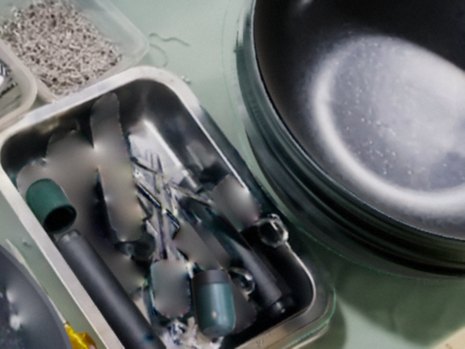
From the image, the width of the black handle at (228, 236) is estimated at 0.03 meters.
The longest visible dimension of the black handle at (228, 236) is 0.13 meters.
